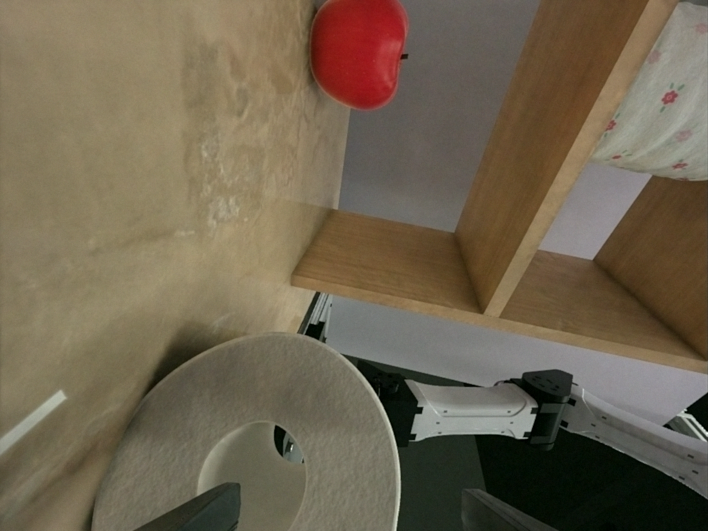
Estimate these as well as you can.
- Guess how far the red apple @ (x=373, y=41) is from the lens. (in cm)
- About 19.1 cm.
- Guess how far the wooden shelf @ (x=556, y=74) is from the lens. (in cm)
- About 23.7 cm.
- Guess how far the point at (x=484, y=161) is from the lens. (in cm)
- About 37.4 cm.
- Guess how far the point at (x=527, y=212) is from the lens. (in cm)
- About 23.8 cm.
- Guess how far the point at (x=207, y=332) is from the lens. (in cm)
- About 15.1 cm.
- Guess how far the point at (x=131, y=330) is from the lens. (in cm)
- About 10.0 cm.
